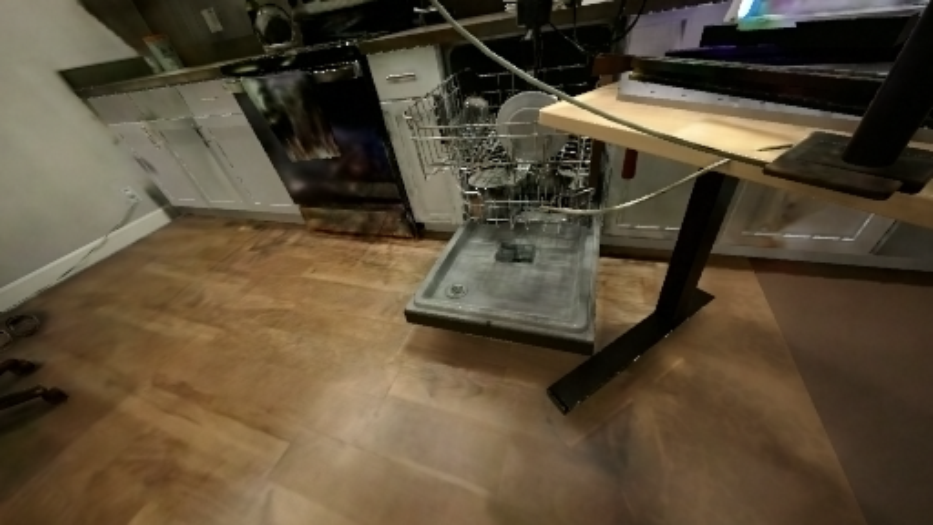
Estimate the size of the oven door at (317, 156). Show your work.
True span ≈ 66.4 cm
Edge pixels: (291, 69), (333, 205)
Apparent span = sqrt((333 - 291)^2 + (205 - 69)^2) = 142 px
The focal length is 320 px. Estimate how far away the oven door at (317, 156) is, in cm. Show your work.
Depth = focal length * true span / apparent span = 320 * 66.4 / 142 = 149.6 cm
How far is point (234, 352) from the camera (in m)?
1.31
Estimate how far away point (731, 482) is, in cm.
75.4
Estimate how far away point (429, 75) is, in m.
1.19
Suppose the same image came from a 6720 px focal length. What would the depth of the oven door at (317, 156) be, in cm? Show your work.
Depth = focal length * true span / apparent span = 6720 * 66.4 / 142 = 3142.3 cm
